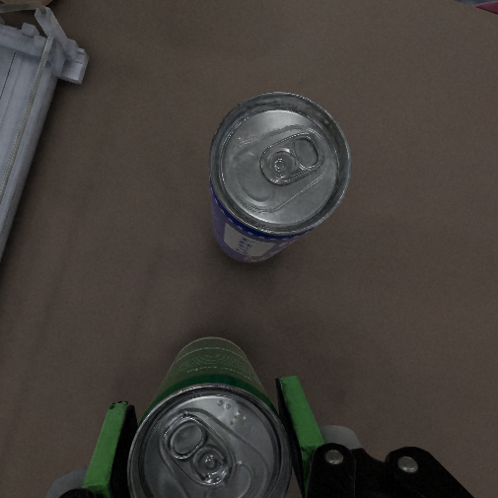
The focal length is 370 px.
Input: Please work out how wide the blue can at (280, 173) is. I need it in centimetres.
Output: 5.2 cm
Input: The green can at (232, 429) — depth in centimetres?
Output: 11.9 cm
